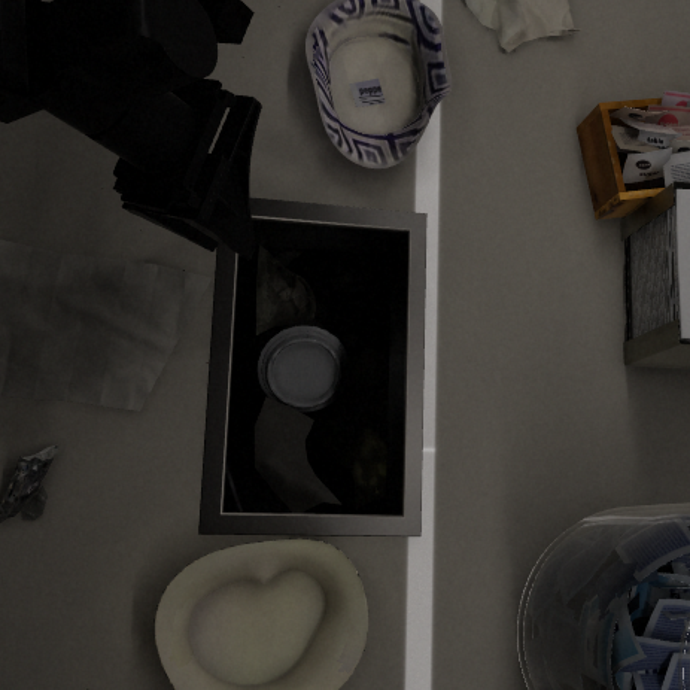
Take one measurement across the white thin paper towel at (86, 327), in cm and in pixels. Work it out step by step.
True size ≈ 12.1 cm
Edge pixels: (75, 402), (98, 258)
Apparent size = sqrt((98 - 75)^2 + (402 - 258)^2) = 146 px
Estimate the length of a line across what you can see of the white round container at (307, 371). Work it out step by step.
True size ≈ 9.6 cm
Edge pixels: (272, 336), (335, 400)
Apparent size = sqrt((335 - 272)^2 + (400 - 336)^2) = 90 px
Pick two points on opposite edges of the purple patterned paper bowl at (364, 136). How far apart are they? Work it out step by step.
True size ≈ 12.4 cm
Edge pixels: (316, 94), (448, 60)
Apparent size = sqrt((448 - 316)^2 + (94 - 60)^2) = 136 px
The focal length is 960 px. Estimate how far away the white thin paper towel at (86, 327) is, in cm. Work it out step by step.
Depth = focal length * true size / apparent size = 960 * 12.1 / 146 = 79.6 cm
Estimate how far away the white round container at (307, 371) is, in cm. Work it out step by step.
Depth = focal length * true size / apparent size = 960 * 9.6 / 90 = 102.4 cm
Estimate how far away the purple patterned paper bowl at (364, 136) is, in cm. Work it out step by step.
Depth = focal length * true size / apparent size = 960 * 12.4 / 136 = 87.5 cm
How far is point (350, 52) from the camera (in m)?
0.890
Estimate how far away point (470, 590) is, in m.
0.822
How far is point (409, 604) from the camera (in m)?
0.808
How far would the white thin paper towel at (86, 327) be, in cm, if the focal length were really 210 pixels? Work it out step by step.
Depth = focal length * true size / apparent size = 210 * 12.1 / 146 = 17.4 cm
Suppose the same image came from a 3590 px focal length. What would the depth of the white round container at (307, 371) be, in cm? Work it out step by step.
Depth = focal length * true size / apparent size = 3590 * 9.6 / 90 = 382.9 cm
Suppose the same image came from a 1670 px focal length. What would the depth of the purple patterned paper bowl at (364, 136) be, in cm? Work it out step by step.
Depth = focal length * true size / apparent size = 1670 * 12.4 / 136 = 152.3 cm
